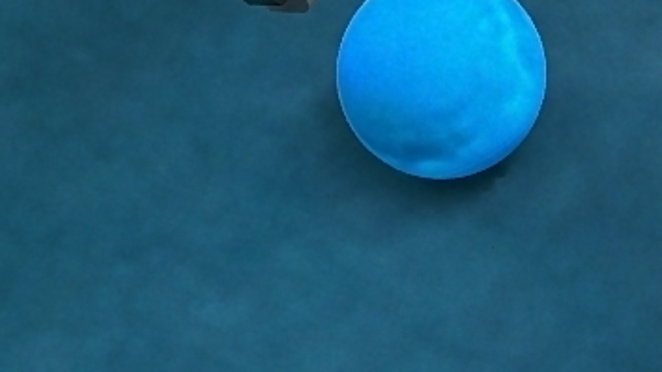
Question: How much distance separates the camera from pixel 32,180? [mm]
Answer: about 745 mm

Question: In this picture, how far from the camera is pixel 8,329? [mm]
Answer: about 712 mm

Question: So how far away from us is the blue ball at 457,36 in this picture? [mm]
Answer: about 686 mm

Question: How far does pixel 481,212 lie from the point of view of this shot? [mm]
Answer: about 724 mm

Question: Tell me the distance between pixel 57,346 and the blue ball at 457,36. [mm]
Answer: about 150 mm

Question: From where this photo was taken, how far away is pixel 277,118? [mm]
Answer: about 752 mm

Question: Distance between pixel 8,329 and pixel 14,212 please
[mm]
Answer: about 44 mm

Question: Give me the depth of pixel 57,346. [mm]
Answer: about 707 mm

